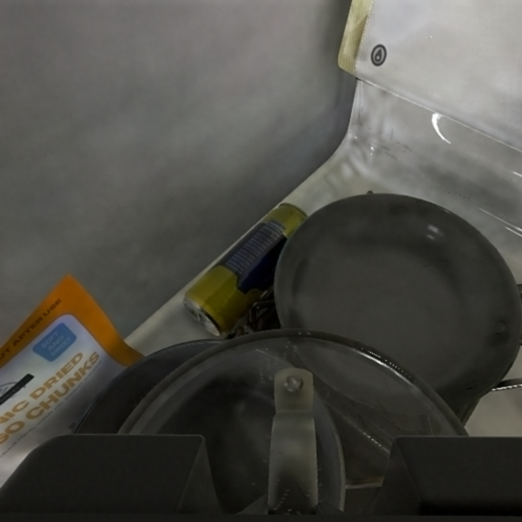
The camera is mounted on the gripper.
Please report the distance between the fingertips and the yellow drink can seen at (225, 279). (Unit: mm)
Approximately 247 millimetres
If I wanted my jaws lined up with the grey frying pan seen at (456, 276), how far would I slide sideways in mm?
Right: 159 millimetres
